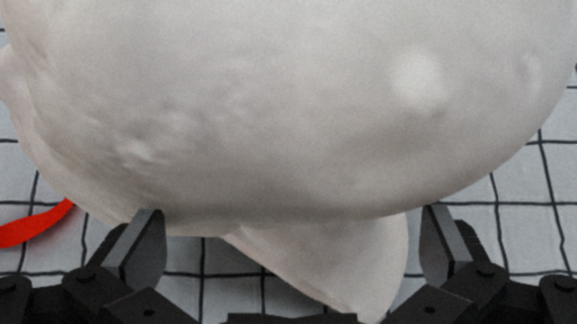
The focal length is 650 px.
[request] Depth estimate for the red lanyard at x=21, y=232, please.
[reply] About 40.0 cm.
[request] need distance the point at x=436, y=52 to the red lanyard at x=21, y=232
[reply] About 32.4 cm.
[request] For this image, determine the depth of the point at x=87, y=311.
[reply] About 15.6 cm.
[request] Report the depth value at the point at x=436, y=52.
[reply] About 15.4 cm.
